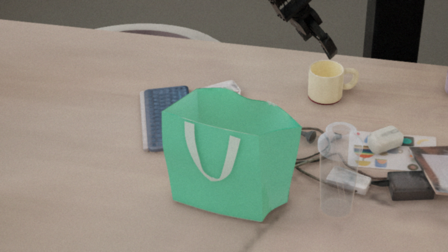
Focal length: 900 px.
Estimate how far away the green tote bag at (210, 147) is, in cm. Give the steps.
Physical span ≈ 29.2 cm
Endpoints: (162, 138), (294, 165)
Apparent span = √((294 - 162)² + (165 - 138)²) = 135 px
Depth = focal length · physical span / apparent span = 900 · 29.2 / 135 = 194.7 cm
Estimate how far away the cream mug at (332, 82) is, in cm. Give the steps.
Physical span ≈ 11.5 cm
Endpoints: (332, 103), (334, 61)
Apparent span = √((334 - 332)² + (103 - 61)²) = 42 px
Depth = focal length · physical span / apparent span = 900 · 11.5 / 42 = 246.4 cm
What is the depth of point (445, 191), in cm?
199.5
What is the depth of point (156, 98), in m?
2.409
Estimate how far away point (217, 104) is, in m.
1.997
